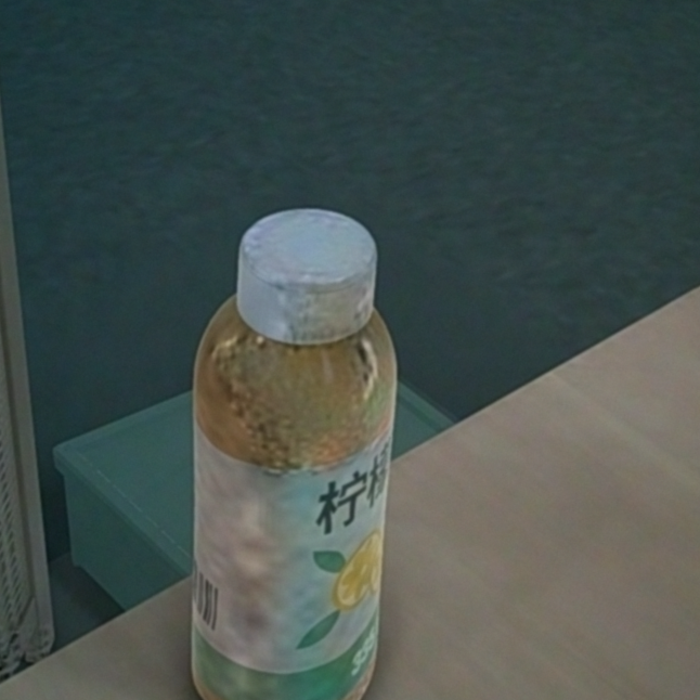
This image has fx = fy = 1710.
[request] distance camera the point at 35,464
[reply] ~143.7 cm
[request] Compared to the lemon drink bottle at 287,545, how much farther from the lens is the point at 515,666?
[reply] ~8.5 cm
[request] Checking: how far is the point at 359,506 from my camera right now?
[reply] ~52.1 cm
